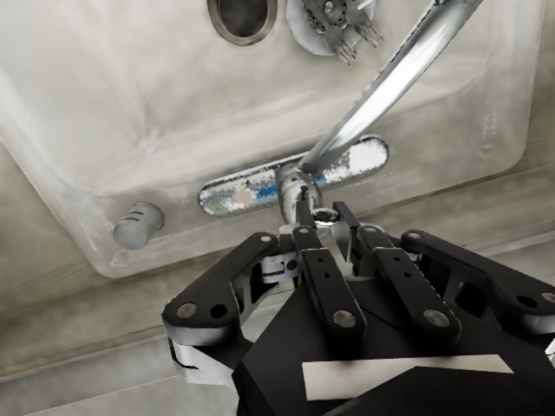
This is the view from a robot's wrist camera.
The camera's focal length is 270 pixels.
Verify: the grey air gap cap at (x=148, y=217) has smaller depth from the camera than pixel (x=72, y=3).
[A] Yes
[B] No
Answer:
A
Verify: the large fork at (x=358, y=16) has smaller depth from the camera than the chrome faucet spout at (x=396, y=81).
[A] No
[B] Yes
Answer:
A
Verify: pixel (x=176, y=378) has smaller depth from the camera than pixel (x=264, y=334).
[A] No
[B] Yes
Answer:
A
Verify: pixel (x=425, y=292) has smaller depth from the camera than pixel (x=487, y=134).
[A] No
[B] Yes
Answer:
B
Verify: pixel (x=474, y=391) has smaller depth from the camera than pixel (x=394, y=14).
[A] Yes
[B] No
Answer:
A
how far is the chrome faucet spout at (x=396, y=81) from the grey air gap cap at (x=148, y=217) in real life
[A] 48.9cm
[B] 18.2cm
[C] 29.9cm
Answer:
C
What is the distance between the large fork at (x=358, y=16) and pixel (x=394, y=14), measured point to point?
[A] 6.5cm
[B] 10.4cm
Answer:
A
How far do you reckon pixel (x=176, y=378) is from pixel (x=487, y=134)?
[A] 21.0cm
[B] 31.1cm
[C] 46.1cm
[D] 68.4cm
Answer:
C
